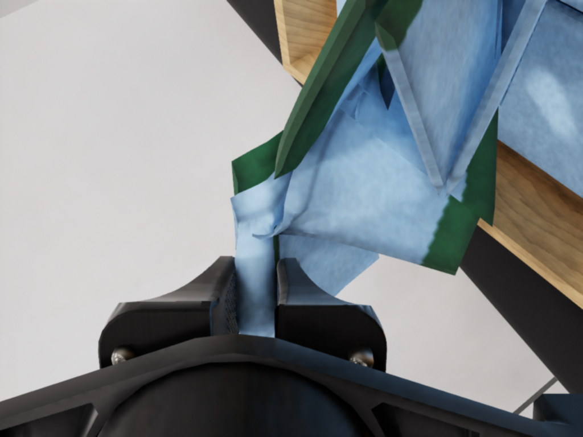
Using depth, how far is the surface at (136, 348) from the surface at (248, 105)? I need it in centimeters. 33.7 cm.
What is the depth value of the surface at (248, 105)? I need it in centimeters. 46.5 cm.
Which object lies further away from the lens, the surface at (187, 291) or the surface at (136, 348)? The surface at (187, 291).
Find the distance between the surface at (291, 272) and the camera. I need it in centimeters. 19.1 cm.
